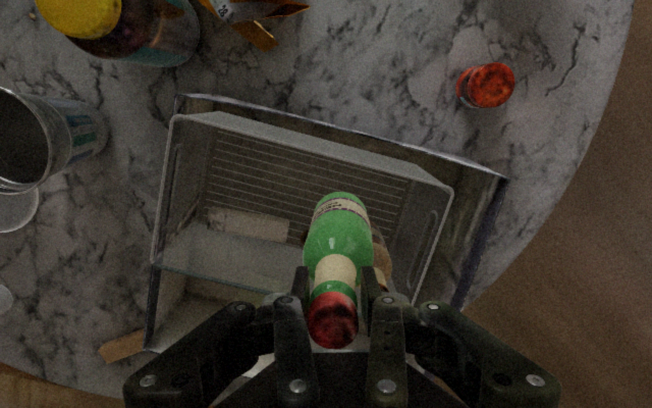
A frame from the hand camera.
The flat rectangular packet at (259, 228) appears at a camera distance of 46.5 cm.
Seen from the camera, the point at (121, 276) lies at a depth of 51.0 cm.
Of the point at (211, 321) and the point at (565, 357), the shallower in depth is the point at (211, 321).
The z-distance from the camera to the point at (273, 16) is 35.1 cm.
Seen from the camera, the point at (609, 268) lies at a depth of 131.0 cm.
